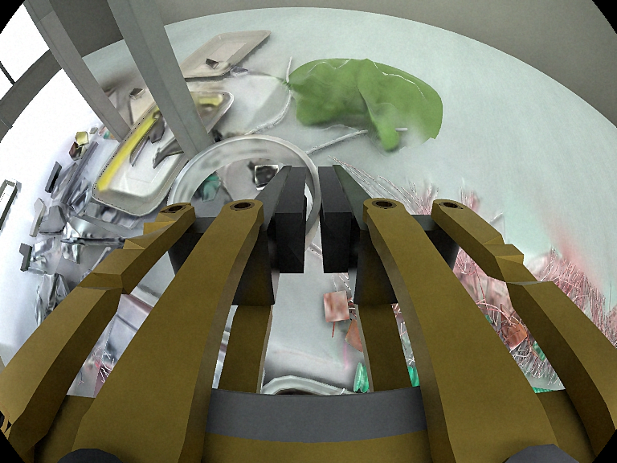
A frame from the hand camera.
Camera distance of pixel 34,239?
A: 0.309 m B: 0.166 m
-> A
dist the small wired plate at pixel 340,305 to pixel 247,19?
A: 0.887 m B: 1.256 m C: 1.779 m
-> A
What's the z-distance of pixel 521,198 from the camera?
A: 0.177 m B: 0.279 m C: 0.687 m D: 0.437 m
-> B
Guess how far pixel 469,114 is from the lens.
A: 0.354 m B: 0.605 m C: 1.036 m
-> A
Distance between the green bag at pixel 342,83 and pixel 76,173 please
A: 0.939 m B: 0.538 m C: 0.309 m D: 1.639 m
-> B
